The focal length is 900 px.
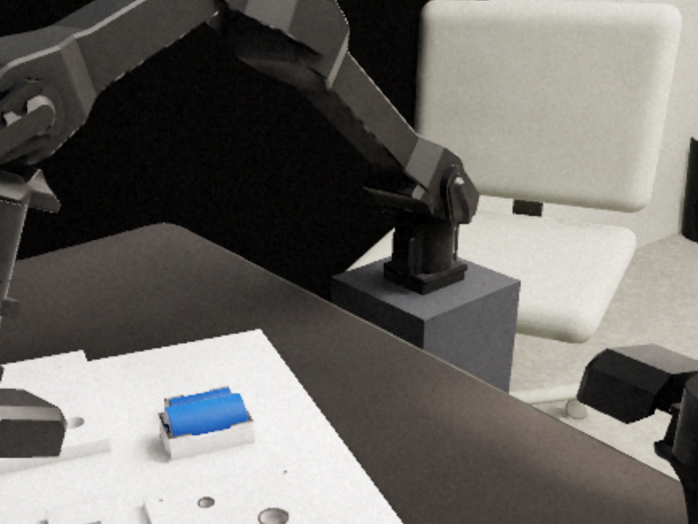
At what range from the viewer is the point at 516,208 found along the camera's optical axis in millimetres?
2217

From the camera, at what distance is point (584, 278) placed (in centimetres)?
182.8

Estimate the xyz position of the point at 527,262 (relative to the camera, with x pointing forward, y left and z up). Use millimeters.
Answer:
(1904, -361, -6)

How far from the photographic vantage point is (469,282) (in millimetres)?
959

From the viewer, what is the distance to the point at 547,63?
78.65 inches

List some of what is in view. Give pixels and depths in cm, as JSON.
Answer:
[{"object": "large blue cylinder", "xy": [210, 413], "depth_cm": 65.0}]

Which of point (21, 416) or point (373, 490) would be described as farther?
point (373, 490)

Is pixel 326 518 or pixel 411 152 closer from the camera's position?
pixel 326 518

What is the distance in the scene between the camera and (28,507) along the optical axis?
59.0 centimetres

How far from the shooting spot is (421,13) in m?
2.080

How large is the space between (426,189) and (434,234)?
0.073m

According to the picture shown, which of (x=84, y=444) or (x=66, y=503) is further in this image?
(x=84, y=444)

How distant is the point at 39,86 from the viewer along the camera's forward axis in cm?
48.7

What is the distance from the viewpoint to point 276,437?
0.674 metres

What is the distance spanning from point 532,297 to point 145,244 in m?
0.905

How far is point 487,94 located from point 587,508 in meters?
1.557

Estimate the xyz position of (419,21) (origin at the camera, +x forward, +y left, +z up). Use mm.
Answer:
(2089, -148, 520)

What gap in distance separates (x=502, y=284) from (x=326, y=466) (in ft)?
1.246
